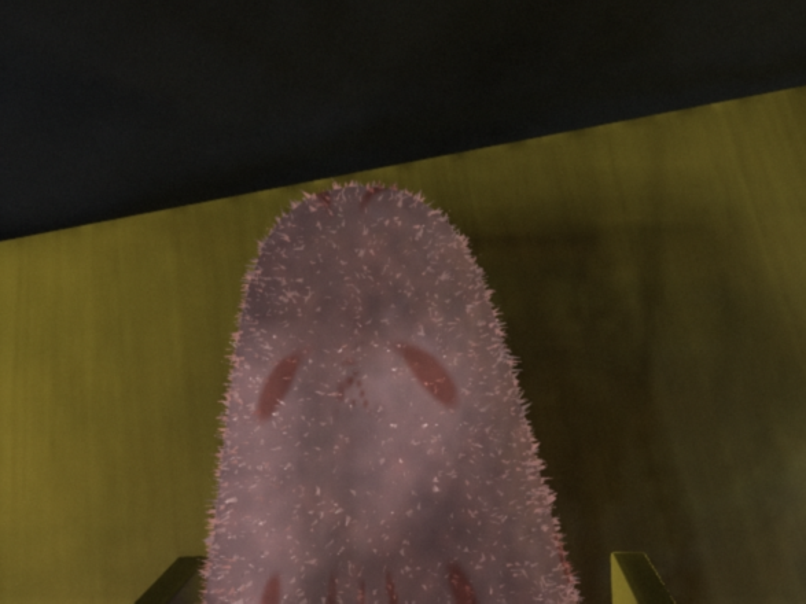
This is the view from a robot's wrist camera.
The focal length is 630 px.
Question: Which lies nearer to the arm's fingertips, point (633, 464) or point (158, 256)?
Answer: Point (633, 464)

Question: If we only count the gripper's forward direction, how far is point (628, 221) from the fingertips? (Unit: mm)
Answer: 92 mm

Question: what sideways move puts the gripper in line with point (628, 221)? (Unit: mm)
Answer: 71 mm to the right

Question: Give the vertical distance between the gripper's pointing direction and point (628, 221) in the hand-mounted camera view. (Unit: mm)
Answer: 86 mm up

